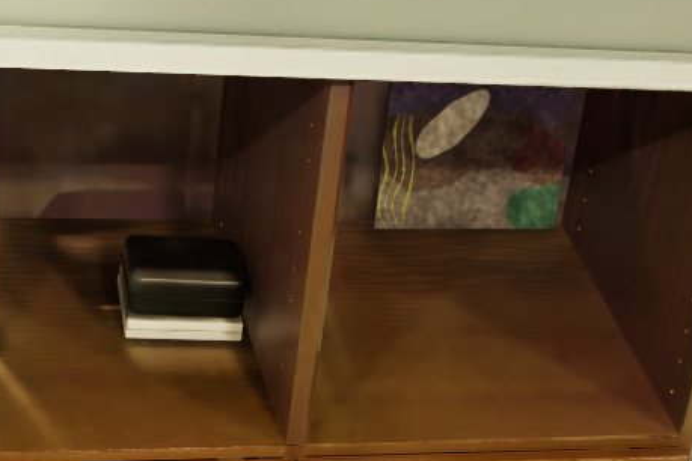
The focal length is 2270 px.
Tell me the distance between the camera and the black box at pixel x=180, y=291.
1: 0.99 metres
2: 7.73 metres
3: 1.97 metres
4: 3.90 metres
3
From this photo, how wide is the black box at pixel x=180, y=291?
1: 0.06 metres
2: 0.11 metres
2
